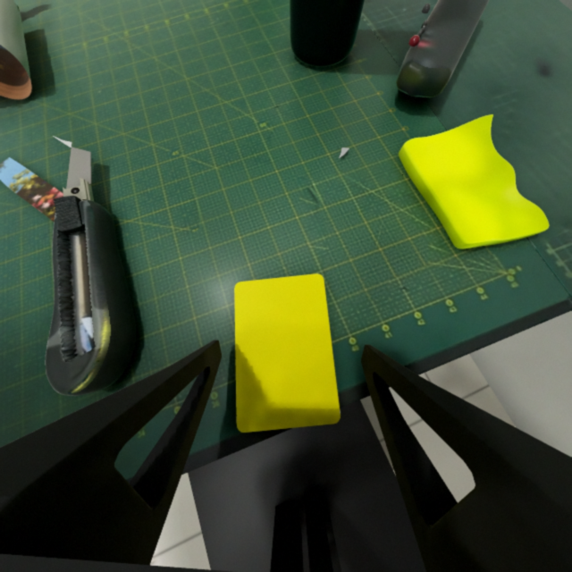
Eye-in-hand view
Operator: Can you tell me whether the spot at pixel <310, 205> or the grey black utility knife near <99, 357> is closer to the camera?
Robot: the grey black utility knife near <99, 357>
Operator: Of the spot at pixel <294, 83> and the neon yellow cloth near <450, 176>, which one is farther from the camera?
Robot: the spot at pixel <294, 83>
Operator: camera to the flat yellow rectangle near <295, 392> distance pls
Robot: about 10.8 cm
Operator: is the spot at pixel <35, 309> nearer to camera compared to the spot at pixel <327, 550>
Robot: yes
